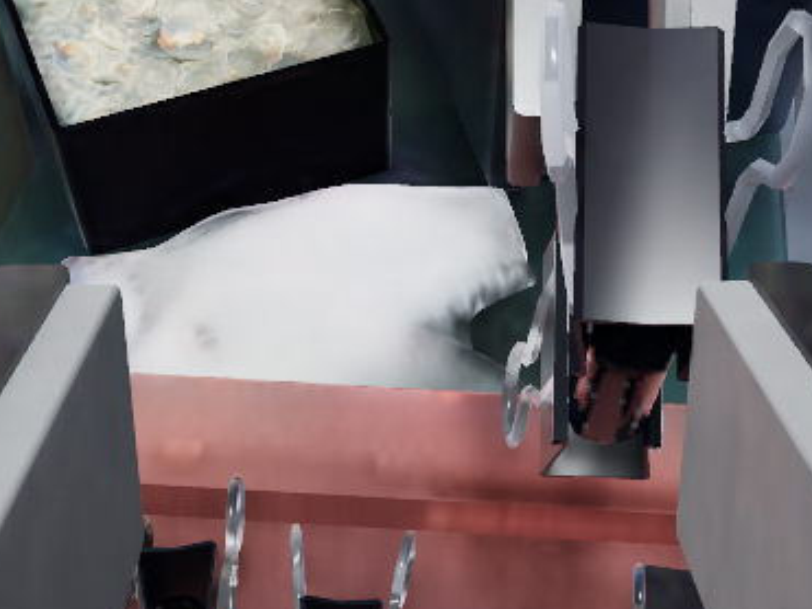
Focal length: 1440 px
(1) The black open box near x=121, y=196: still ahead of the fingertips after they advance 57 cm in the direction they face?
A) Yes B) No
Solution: B
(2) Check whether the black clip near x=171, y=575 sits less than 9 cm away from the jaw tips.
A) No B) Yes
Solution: A
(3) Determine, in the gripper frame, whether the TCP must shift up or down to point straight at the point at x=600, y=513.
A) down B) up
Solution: A
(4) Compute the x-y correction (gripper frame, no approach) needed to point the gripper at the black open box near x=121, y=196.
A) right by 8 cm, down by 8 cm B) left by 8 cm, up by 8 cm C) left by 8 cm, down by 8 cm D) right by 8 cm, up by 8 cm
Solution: C
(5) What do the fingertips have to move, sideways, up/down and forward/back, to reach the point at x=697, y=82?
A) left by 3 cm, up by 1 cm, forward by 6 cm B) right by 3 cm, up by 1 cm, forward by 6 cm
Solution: B
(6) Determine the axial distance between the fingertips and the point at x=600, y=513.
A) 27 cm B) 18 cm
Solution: B
